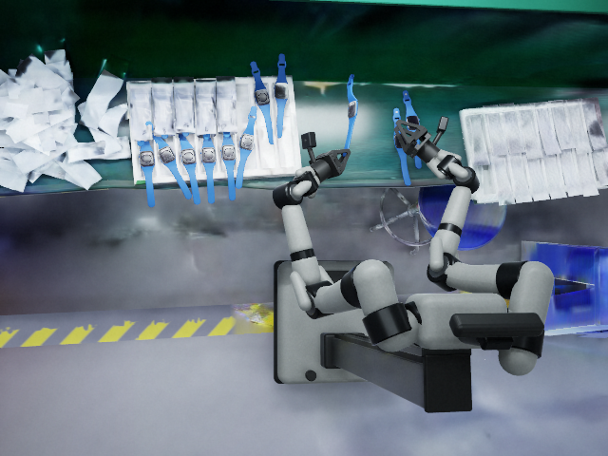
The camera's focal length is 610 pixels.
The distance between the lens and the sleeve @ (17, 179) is 1.69 metres.
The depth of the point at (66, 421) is 2.35 metres.
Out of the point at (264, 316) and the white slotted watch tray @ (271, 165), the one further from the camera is the point at (264, 316).
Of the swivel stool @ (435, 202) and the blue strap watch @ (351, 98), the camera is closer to the blue strap watch.
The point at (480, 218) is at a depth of 2.17 metres.
